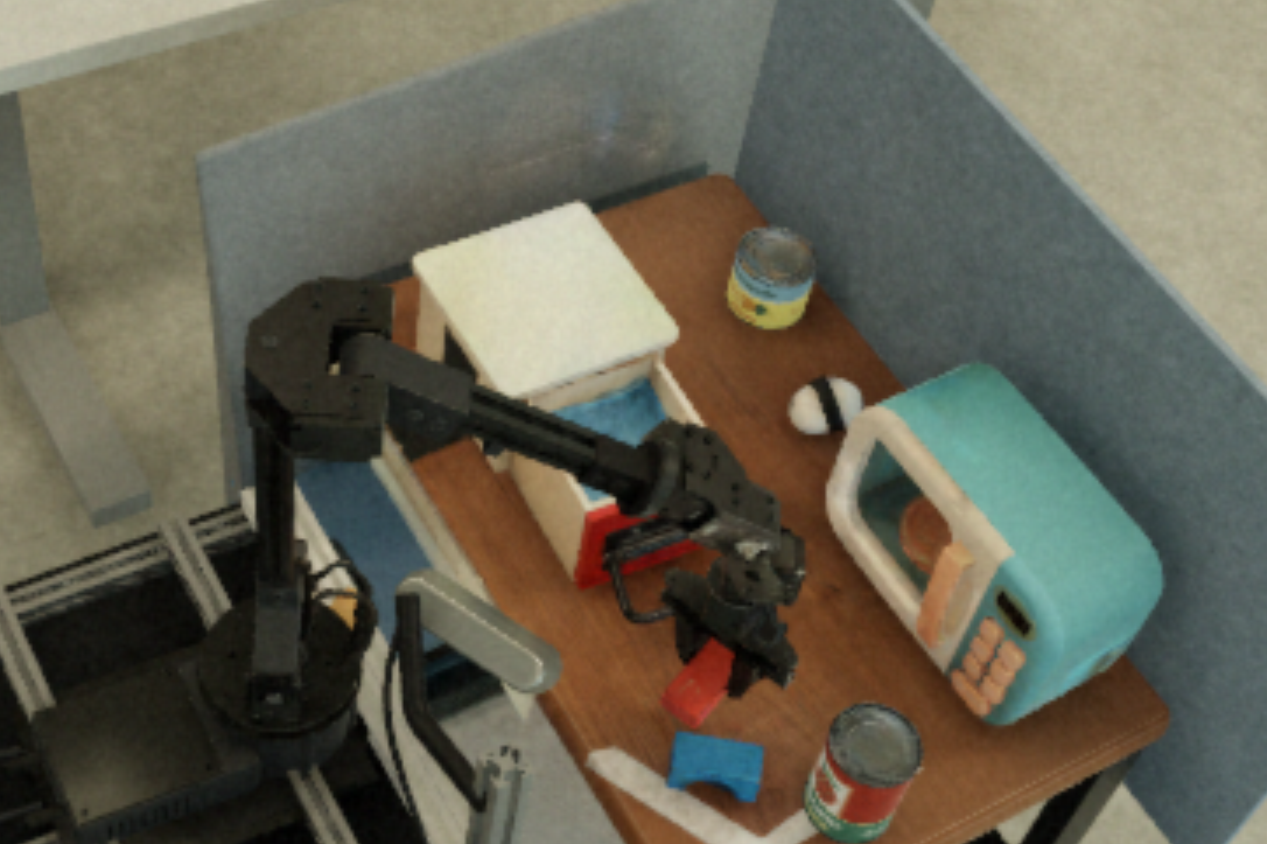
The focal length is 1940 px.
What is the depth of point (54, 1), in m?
1.60
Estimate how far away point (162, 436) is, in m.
2.23
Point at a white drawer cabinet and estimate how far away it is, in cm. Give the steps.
Pixel: (565, 295)
Opposite edges: (417, 338), (636, 276)
Size in the image = √((636 - 417)² + (338 - 276)²) = 228 px
True size ≈ 17.4 cm
Depth = focal length · true size / size in the image = 1940 · 17.4 / 228 = 148.1 cm
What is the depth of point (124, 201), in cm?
245.0
